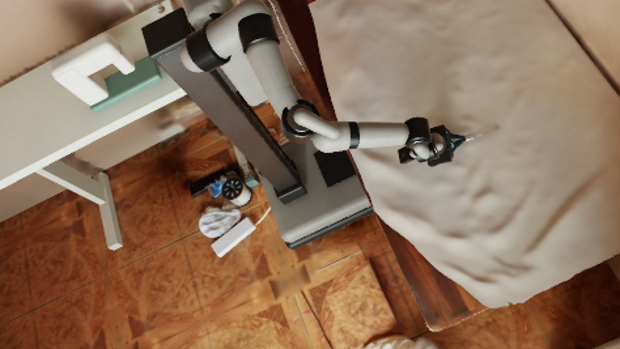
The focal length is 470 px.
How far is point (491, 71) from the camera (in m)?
1.431
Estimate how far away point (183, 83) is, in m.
1.349
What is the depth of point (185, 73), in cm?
132.2
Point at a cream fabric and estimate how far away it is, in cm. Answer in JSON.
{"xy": [538, 220], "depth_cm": 126.5}
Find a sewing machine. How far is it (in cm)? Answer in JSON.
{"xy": [101, 93], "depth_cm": 175.6}
